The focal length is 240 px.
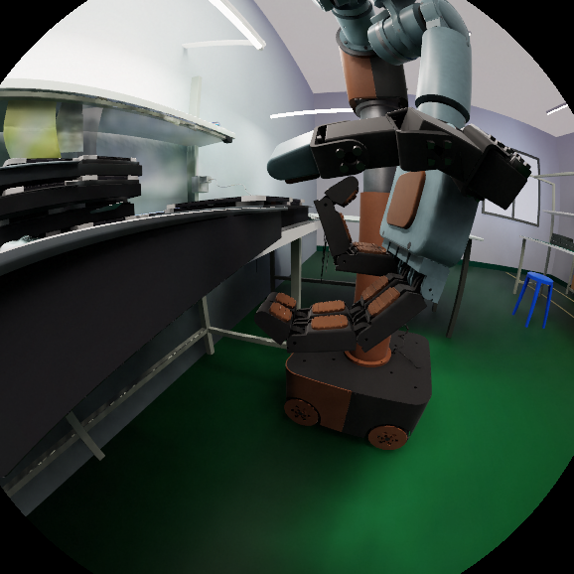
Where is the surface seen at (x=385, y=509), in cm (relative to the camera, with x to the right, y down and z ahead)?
(31.4, 68.4, 44.8)

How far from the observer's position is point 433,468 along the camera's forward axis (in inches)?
21.71

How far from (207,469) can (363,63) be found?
4.507 feet

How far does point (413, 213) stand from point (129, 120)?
0.826 metres

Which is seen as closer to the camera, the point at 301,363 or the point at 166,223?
the point at 166,223

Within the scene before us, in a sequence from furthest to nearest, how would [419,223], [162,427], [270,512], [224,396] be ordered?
[224,396]
[162,427]
[270,512]
[419,223]

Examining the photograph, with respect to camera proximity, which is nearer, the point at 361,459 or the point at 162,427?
the point at 361,459

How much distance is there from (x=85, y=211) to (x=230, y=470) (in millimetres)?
864

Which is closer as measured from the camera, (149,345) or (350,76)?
(350,76)

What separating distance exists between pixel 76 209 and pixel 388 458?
116.4 centimetres

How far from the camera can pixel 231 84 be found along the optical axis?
1128 millimetres

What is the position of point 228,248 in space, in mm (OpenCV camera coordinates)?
(-37, -25, 147)

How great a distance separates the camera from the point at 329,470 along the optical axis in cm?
62.5

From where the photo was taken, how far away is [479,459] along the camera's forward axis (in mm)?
513

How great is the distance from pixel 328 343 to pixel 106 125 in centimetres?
86.9

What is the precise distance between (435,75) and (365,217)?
57.8 cm

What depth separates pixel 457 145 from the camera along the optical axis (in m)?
0.067

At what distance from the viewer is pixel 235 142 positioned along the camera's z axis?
132.5 cm

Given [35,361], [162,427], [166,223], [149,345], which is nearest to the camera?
[35,361]

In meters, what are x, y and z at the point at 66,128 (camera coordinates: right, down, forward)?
(-0.502, -0.365, 0.276)

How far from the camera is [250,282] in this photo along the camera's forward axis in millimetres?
1796

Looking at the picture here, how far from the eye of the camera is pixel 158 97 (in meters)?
0.673

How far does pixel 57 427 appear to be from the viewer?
409mm
